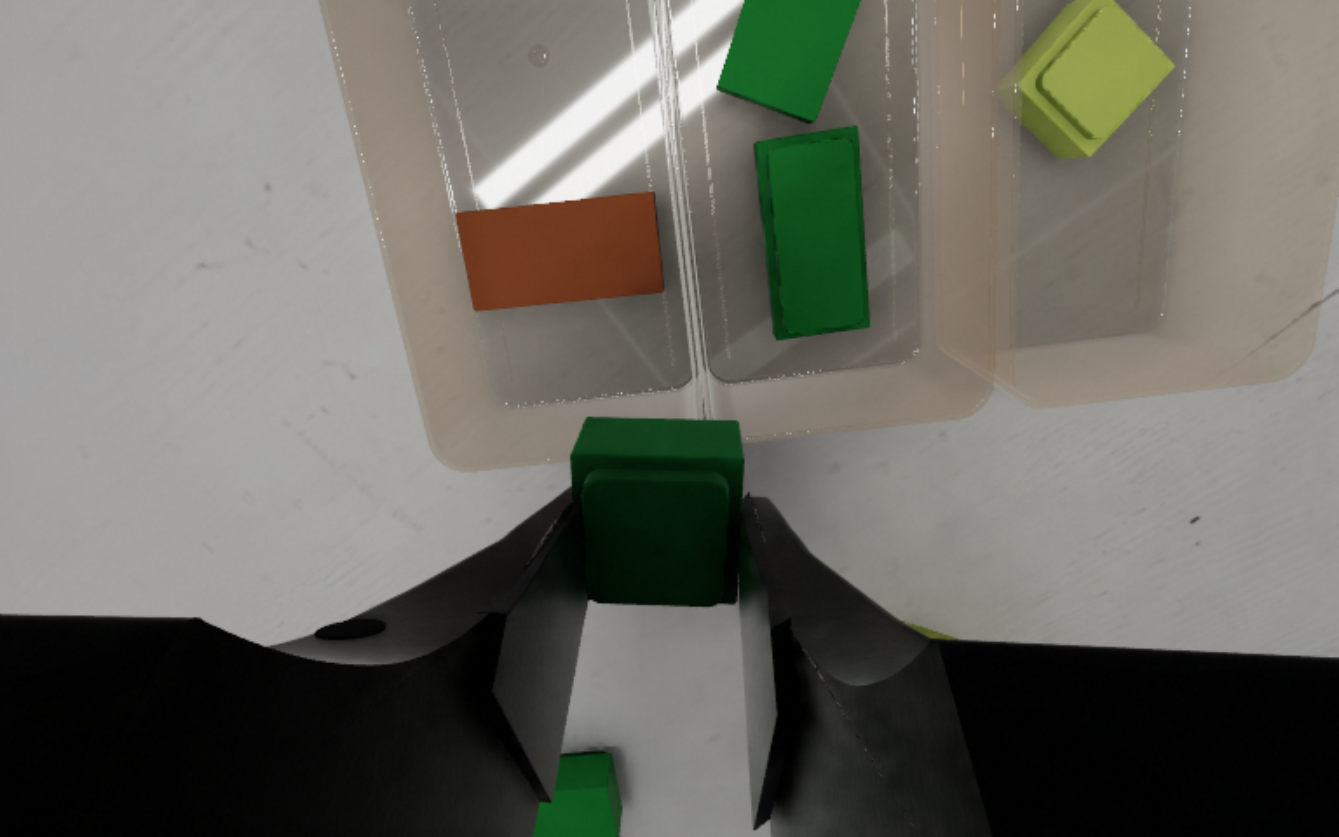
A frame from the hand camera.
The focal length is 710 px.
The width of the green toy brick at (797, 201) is 1.3 in.
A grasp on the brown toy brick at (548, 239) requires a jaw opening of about 1.2 in.
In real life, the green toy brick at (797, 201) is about 2.5 in long.
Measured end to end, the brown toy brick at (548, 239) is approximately 2.6 in.
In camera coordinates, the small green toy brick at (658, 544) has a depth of 5.1 in.
